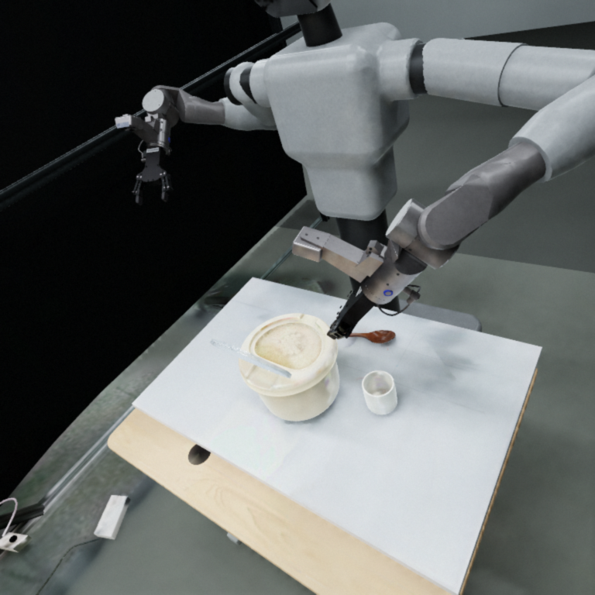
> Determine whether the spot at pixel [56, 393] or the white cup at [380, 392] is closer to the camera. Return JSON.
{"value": "white cup at [380, 392]"}
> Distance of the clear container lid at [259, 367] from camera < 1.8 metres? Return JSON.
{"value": true}
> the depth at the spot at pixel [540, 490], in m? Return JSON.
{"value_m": 1.30}
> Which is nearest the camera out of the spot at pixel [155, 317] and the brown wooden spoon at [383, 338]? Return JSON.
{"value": "brown wooden spoon at [383, 338]"}
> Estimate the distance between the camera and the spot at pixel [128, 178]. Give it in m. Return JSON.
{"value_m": 1.88}
